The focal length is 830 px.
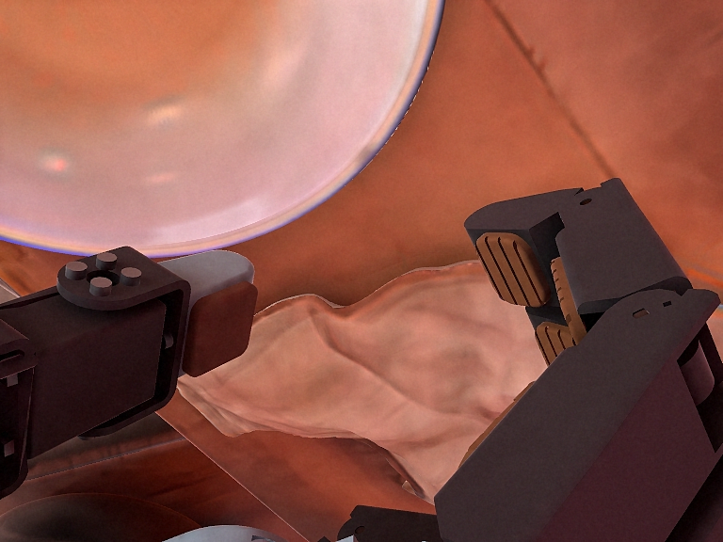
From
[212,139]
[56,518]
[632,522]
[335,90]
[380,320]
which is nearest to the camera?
[632,522]

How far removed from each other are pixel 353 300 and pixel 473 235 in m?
0.153

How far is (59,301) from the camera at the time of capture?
0.154 meters

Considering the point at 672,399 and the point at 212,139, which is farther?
the point at 212,139

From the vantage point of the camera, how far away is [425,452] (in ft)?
1.118

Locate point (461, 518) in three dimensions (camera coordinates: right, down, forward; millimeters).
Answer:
(12, 30, 101)

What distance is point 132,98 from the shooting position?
258 mm

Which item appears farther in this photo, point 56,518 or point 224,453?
point 56,518

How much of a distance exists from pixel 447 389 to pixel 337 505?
0.164 meters

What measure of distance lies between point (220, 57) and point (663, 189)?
0.153 meters

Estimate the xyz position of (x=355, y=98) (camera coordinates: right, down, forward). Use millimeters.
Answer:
(-2, -49, 236)

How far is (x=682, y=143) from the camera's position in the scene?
26.8 cm

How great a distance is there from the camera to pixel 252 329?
1.097 ft

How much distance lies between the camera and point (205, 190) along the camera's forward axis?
10.43 inches

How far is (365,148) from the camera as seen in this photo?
9.36 inches

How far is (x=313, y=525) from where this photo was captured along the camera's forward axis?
46.8 centimetres

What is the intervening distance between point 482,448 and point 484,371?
19.6 centimetres

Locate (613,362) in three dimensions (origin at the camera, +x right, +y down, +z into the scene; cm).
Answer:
(3.4, 1.2, 11.3)

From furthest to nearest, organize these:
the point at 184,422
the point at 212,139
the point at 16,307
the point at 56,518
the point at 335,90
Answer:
the point at 56,518
the point at 184,422
the point at 212,139
the point at 335,90
the point at 16,307

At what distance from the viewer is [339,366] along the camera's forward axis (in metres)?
0.323

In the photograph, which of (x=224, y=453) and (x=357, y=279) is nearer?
(x=357, y=279)

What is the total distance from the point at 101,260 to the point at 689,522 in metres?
0.111

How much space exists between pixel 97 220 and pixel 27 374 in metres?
0.138
